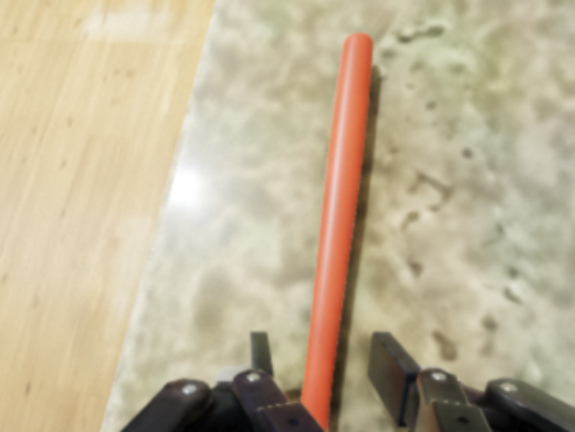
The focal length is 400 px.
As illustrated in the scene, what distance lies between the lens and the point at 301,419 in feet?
0.28

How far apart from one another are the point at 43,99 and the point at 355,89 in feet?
5.03

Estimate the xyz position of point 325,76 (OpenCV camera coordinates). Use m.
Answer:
(0.019, -0.071, 0.254)

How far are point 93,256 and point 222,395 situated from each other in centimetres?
118.7

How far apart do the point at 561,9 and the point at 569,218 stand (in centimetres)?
12.6

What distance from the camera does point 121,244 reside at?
116.7 cm

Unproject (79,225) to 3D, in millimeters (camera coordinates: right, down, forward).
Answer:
(-640, 49, 1208)

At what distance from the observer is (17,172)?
4.313 ft

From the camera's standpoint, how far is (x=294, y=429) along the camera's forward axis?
8.2 cm

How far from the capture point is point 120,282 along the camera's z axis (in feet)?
3.64

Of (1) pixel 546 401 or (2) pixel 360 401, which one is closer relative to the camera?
(1) pixel 546 401

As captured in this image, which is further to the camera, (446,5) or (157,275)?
(446,5)

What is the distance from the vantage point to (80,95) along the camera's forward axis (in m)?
1.44

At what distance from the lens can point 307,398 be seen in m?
0.16

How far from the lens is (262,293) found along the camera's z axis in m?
0.20

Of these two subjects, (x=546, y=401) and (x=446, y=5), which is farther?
(x=446, y=5)

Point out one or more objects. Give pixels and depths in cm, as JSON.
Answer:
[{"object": "red utensil", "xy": [327, 303], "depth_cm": 17.7}]

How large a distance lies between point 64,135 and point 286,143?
1368 millimetres
